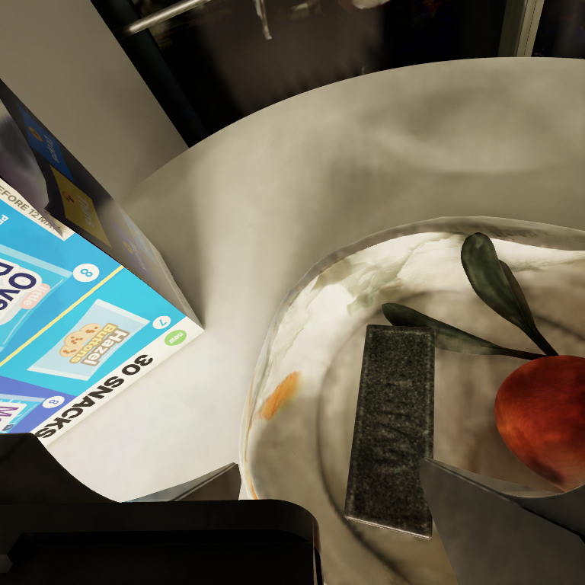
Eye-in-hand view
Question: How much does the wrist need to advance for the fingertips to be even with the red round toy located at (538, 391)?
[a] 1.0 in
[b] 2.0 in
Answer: b

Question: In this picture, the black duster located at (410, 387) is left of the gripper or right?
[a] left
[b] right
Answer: b

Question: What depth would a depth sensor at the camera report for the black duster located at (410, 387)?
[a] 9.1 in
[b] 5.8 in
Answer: a

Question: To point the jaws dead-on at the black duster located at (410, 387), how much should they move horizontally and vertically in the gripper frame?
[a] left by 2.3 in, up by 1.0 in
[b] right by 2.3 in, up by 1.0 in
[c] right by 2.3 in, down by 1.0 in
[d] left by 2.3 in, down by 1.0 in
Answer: c

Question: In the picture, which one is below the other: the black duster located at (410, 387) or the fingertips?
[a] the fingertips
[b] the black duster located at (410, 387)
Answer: a

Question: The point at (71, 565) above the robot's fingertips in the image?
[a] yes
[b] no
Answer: b

